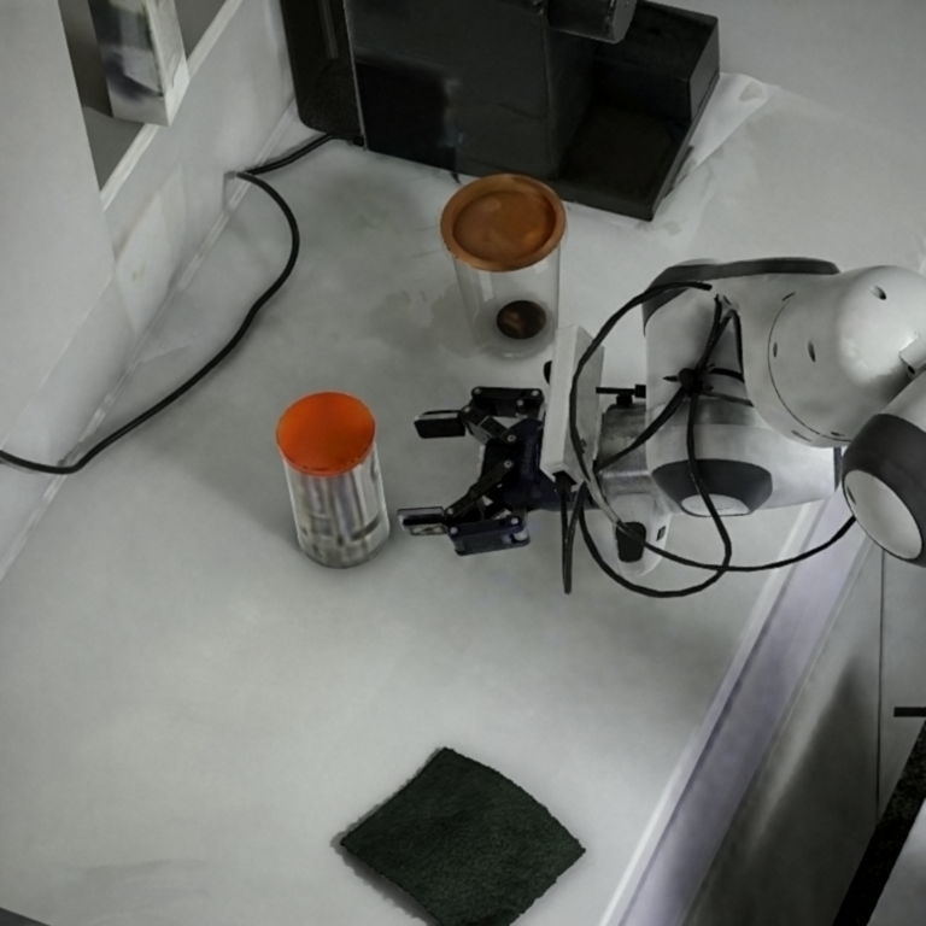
Could you tell me whether the orange canister lid at pixel (338, 418) would fit into a gap 0.06m wide? (Y/N)
N
What depth does the camera see the orange canister lid at pixel (338, 418) at? Use m. Digits only.
2.86
I'd like the distance from the camera to the dark cloth. Use m. Digits only.
2.74
